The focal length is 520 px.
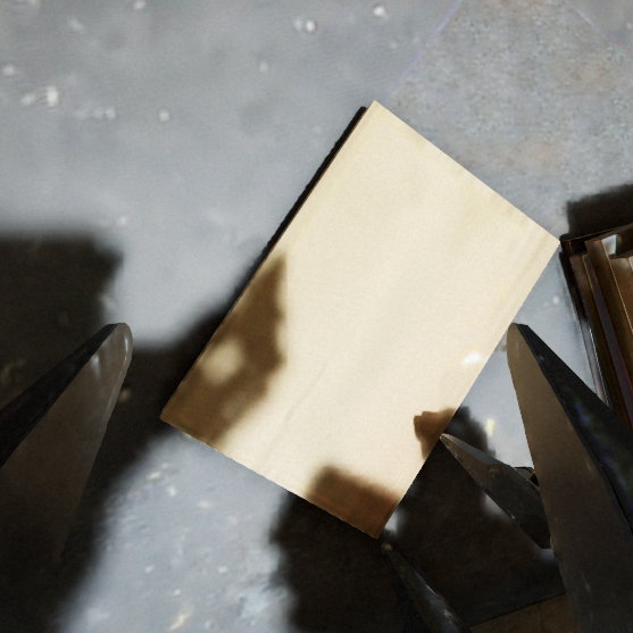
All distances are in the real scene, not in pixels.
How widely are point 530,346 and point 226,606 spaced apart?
8.92 inches

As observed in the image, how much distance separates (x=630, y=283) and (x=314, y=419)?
0.162 meters

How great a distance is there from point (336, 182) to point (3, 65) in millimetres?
152

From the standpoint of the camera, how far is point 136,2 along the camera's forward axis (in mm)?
228

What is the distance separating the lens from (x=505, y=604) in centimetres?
28.0

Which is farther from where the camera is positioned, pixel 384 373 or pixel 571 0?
pixel 571 0

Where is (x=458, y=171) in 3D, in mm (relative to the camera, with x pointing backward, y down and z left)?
(-243, -73, -71)

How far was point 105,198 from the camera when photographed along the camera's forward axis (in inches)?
9.14

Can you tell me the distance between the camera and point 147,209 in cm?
23.6

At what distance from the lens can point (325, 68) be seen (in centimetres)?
24.5

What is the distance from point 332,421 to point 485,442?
89mm

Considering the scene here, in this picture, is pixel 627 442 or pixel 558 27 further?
pixel 558 27

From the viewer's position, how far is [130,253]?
23.6 cm

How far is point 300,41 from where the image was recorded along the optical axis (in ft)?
0.795

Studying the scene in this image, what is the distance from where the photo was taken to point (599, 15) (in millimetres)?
271

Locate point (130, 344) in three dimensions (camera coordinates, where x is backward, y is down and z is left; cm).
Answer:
(-9.2, 0.4, 3.1)
